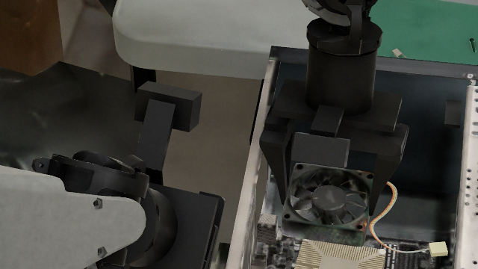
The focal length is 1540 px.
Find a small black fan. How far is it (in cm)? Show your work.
Position in the image: (318, 208)
Edge pixels: (286, 198), (368, 210)
Apparent span = √((368 − 286)² + (210 − 198)²) = 83 px
True span ≈ 7.2 cm
Distance = focal length × true span ÷ apparent span = 1540 × 7.2 ÷ 83 = 133.6 cm
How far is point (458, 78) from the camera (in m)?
1.399
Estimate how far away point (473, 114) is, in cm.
137.3
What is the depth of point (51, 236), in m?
0.914
